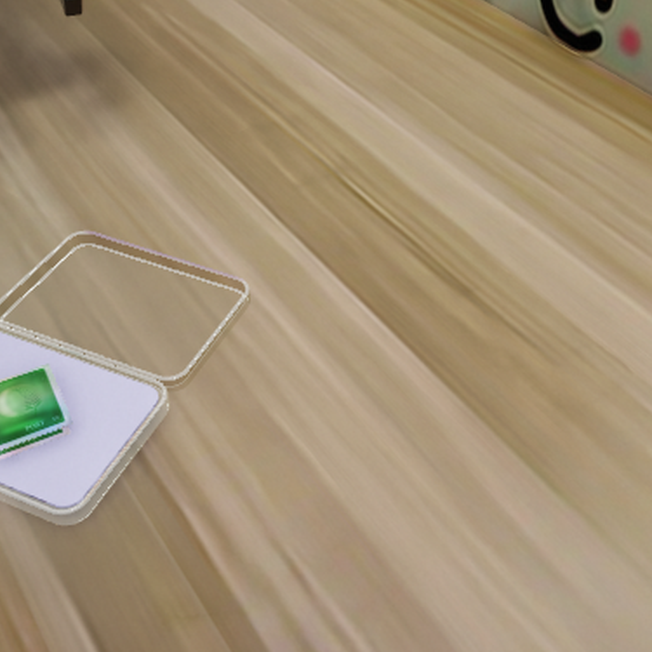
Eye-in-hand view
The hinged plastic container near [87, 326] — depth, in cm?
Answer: about 31.0 centimetres
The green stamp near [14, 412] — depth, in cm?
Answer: about 26.7 centimetres
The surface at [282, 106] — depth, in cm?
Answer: about 42.6 centimetres
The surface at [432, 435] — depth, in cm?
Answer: about 27.5 centimetres
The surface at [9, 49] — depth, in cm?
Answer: about 46.6 centimetres
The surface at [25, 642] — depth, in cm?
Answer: about 22.5 centimetres
